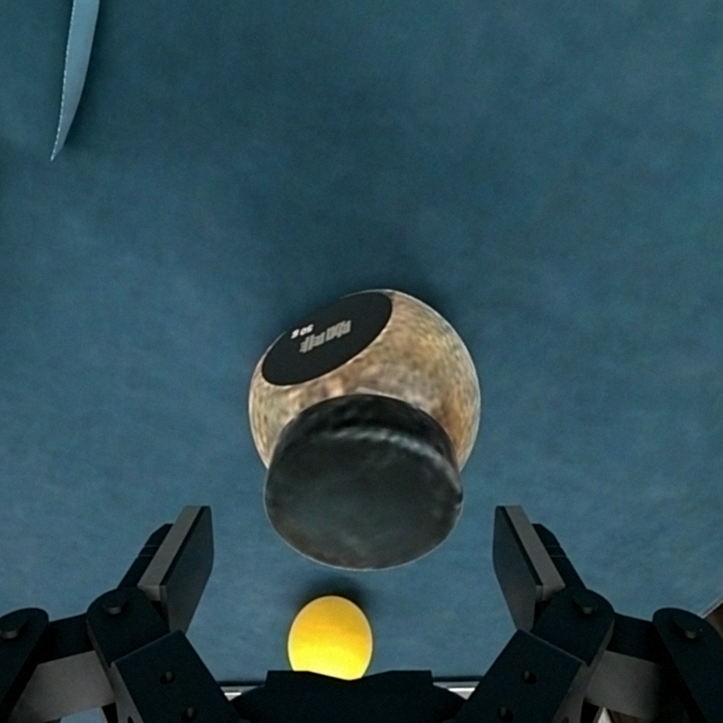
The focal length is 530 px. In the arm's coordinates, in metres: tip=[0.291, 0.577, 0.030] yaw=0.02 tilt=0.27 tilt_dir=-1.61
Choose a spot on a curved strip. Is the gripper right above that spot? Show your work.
Curved strip: pixel (82, 2)
Going straight down, the gripper lands at: (353, 510)
Offset right in the image ≈ -0.093 m
Offset up in the image ≈ 0.145 m
Image right, in the arm's axes = (cos(yaw), sin(yaw)) = (cos(0.02), sin(0.02)) = (1.000, 0.020)
Image up, in the arm's axes = (-sin(yaw), cos(yaw)) = (-0.020, 1.000)
Move = offset right × image right + offset up × image up = -0.093 × (1.000, 0.020) + 0.145 × (-0.020, 1.000) = (-0.096, 0.143) m
Target = tip + move = (0.291, 0.577) + (-0.096, 0.143) = (0.195, 0.720) m
Length of the move = √((-0.096)² + 0.143²) = 0.172 m
Lined up (within 0.02 m)? 0.172 ≥ 0.02, so no
